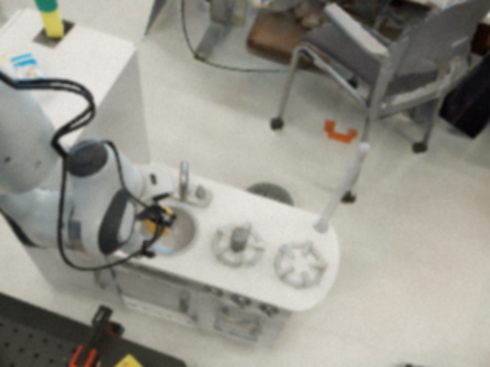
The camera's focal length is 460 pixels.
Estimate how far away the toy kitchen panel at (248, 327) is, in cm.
136.9
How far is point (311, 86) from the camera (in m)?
2.184
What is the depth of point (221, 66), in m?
2.143
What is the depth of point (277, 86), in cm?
214.4
